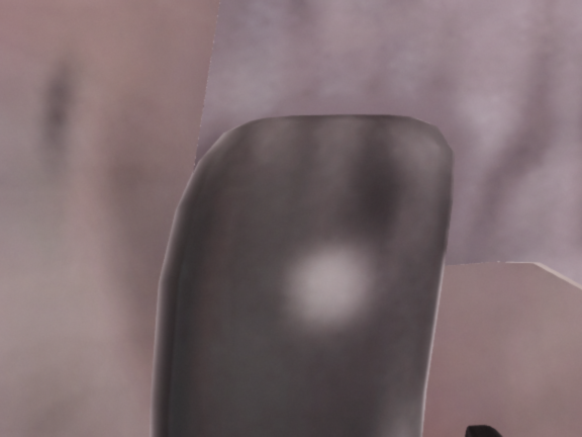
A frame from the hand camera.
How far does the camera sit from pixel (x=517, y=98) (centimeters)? 11.3 cm
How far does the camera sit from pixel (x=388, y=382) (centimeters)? 9.6 cm
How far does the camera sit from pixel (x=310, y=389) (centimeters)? 9.4 cm
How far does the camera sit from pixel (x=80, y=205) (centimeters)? 16.9 cm
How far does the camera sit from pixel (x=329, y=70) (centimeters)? 10.9 cm
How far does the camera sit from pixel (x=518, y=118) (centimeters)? 11.3 cm
